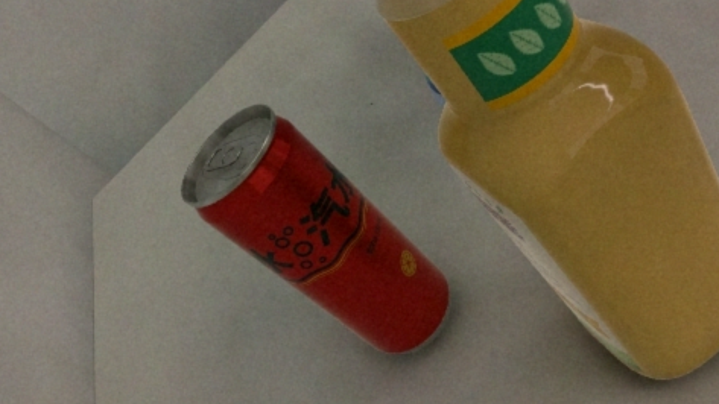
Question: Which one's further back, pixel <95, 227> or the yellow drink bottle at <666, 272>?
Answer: Pixel <95, 227>

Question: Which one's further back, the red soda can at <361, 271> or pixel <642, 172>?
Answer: The red soda can at <361, 271>

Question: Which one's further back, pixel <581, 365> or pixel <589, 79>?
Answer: Pixel <581, 365>

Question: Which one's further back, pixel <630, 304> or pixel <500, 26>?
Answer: Pixel <630, 304>

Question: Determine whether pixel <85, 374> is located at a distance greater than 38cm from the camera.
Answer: Yes

